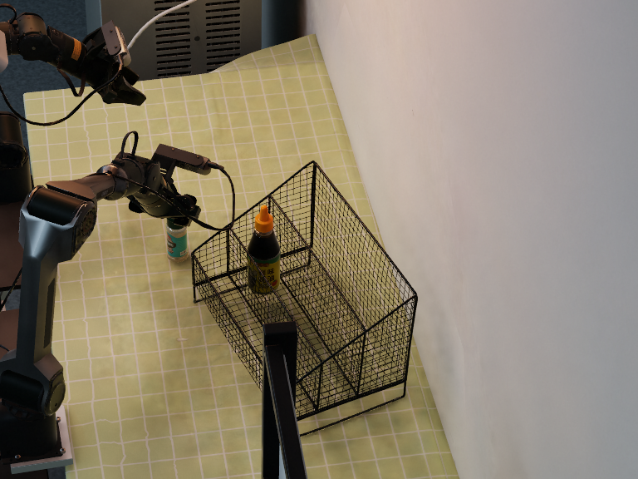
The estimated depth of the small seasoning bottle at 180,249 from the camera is three hundred two centimetres.
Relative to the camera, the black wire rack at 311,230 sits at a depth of two hundred ninety-nine centimetres.
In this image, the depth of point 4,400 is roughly two hundred sixty-four centimetres.
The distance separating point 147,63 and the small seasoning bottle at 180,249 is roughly seventy centimetres.
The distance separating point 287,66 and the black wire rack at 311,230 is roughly fifty-nine centimetres.
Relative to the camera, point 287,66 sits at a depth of three hundred forty-seven centimetres.
